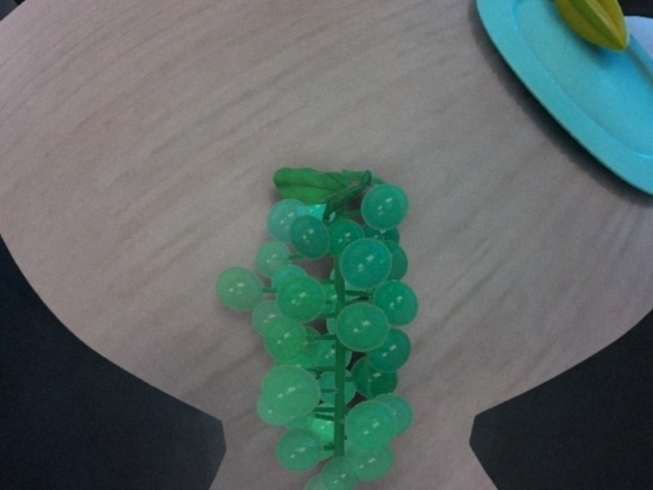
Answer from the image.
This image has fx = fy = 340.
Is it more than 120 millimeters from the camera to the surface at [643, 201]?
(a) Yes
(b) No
a
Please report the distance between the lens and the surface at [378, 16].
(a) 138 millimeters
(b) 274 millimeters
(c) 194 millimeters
c
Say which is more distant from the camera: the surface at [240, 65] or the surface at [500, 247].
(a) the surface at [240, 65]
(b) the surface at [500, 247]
a
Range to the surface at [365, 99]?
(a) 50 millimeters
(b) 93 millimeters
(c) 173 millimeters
c
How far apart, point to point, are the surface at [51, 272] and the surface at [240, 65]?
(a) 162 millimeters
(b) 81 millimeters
a
